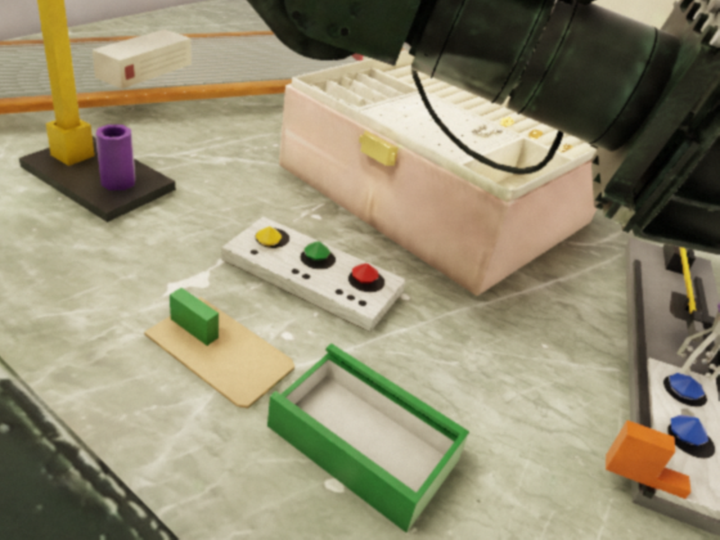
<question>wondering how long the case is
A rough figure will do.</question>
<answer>about 9 cm</answer>
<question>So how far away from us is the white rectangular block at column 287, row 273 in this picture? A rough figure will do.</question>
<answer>about 43 cm</answer>
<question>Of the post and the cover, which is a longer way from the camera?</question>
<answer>the post</answer>
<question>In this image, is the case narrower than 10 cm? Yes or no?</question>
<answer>yes</answer>
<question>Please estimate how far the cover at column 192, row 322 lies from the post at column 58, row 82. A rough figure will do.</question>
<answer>about 24 cm</answer>
